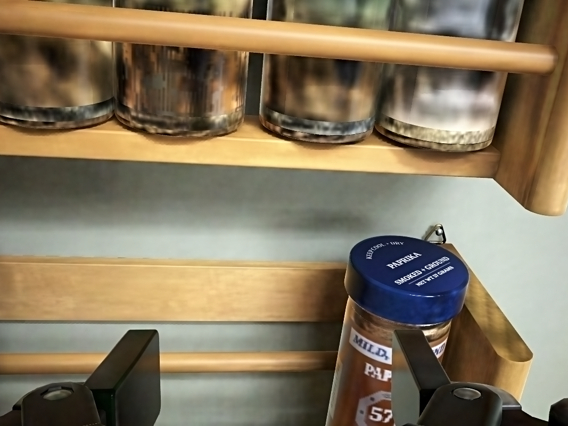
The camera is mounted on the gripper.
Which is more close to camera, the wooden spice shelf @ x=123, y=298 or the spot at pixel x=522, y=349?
The spot at pixel x=522, y=349
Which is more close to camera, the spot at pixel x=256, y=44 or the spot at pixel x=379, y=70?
The spot at pixel x=256, y=44
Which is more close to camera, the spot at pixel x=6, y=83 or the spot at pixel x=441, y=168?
The spot at pixel x=6, y=83
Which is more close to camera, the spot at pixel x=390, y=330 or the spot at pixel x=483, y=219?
The spot at pixel x=390, y=330
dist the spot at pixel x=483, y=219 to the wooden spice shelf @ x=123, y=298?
~7.2 inches
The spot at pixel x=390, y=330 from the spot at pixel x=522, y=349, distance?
~2.0 inches
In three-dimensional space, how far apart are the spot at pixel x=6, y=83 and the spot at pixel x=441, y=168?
~6.0 inches
